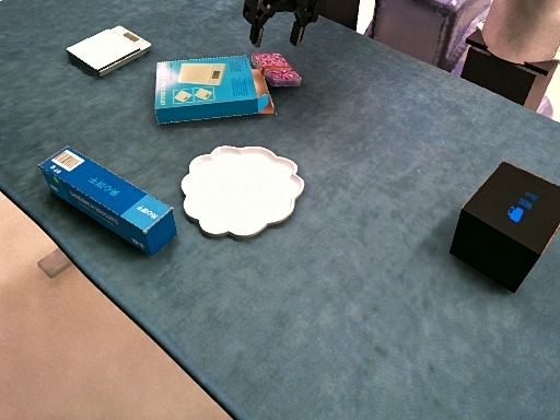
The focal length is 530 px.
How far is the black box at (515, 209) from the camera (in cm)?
68.6
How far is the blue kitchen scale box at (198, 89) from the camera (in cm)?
96.0
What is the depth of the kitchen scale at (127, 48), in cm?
106.0
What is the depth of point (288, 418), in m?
0.576
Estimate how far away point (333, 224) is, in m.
0.754
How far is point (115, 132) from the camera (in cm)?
88.3
